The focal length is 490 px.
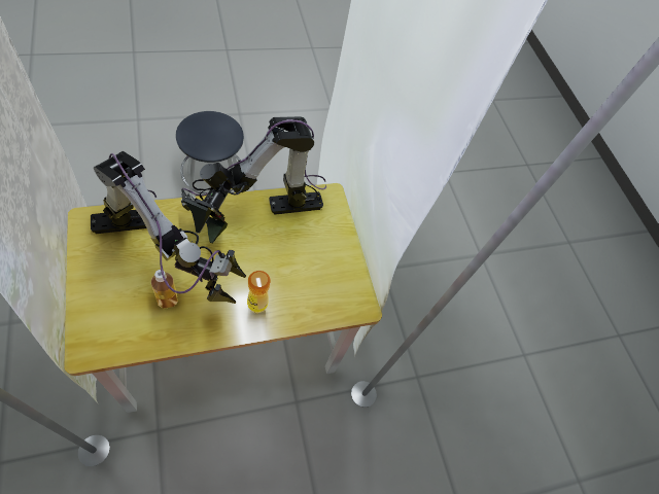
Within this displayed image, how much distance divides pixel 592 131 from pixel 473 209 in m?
2.219

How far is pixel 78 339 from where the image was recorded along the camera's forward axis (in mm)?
1500

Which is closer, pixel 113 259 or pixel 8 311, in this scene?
pixel 113 259

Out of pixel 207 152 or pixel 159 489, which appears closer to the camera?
pixel 159 489

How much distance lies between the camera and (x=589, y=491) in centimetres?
223.2

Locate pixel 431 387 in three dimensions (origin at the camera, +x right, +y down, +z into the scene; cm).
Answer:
(49.4, 67.8, 236.5)

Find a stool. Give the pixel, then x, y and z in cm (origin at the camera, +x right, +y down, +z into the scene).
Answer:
[199,142], at (-61.5, -49.4, 231.8)

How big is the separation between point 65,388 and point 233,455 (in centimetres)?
77.9

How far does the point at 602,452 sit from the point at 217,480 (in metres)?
1.789

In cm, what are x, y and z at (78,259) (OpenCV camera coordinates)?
(-83.3, 4.3, 163.0)

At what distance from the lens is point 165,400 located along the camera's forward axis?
214.7cm

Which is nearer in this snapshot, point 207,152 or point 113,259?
point 113,259

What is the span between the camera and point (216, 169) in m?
1.544

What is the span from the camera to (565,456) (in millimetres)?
2297

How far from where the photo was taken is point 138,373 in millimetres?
2189

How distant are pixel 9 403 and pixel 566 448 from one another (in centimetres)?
227.8

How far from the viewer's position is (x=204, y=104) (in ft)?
10.054

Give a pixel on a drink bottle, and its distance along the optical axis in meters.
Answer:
[255,300], 1.511 meters

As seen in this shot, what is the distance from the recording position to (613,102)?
0.748 m
